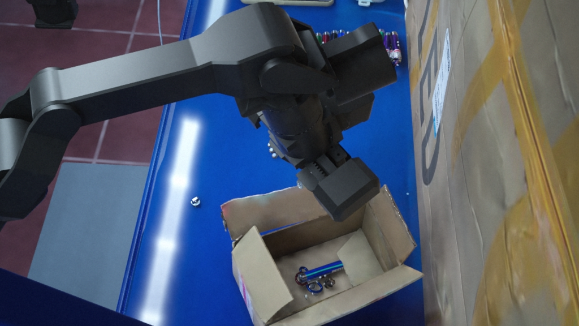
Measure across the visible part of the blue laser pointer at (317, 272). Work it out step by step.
Physical size ≈ 6.4 cm
Endpoints: (299, 279), (343, 264)
Size in the image = √((343 − 299)² + (279 − 264)²) = 46 px
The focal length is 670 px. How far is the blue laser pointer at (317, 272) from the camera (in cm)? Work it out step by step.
Distance = focal length × physical size ÷ size in the image = 670 × 6.4 ÷ 46 = 93.2 cm
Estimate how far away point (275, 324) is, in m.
0.781
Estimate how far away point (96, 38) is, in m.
2.454
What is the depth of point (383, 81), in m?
0.623
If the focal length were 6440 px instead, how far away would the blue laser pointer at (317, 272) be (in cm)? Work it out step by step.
Distance = focal length × physical size ÷ size in the image = 6440 × 6.4 ÷ 46 = 896.0 cm
